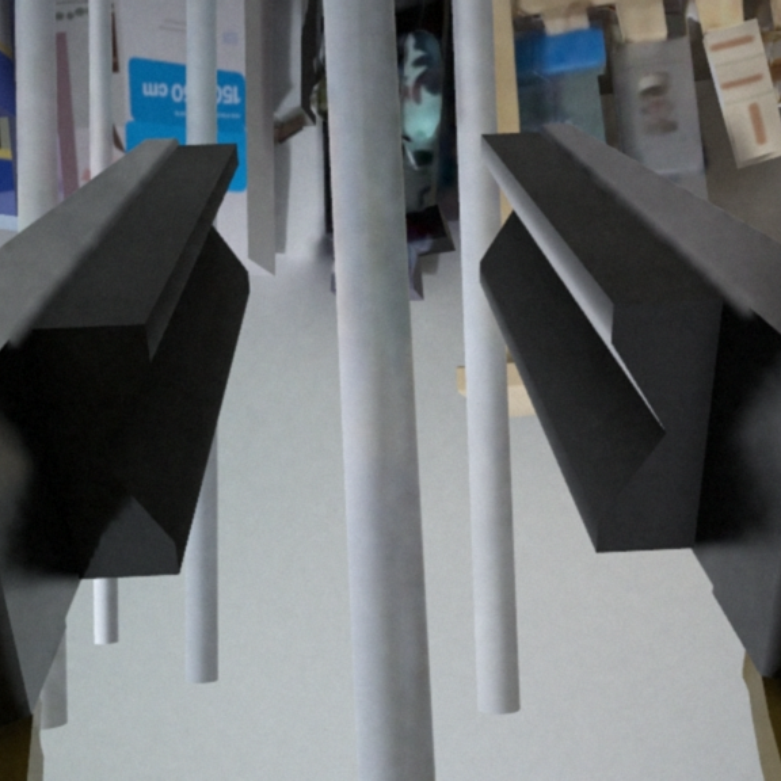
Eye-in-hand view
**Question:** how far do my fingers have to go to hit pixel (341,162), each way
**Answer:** 0.003 m left; 0.001 m up; 0.029 m forward.

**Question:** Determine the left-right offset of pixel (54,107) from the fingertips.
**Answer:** 0.089 m left.

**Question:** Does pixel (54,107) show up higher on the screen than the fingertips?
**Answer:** Yes.

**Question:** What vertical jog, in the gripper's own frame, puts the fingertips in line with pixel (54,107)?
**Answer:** 0.012 m down.

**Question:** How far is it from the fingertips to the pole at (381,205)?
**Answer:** Approximately 0.024 m.

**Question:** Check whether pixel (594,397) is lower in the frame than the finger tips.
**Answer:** Yes.

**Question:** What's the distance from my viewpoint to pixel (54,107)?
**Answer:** Approximately 0.299 m.

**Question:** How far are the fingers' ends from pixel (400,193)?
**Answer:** Approximately 0.028 m.

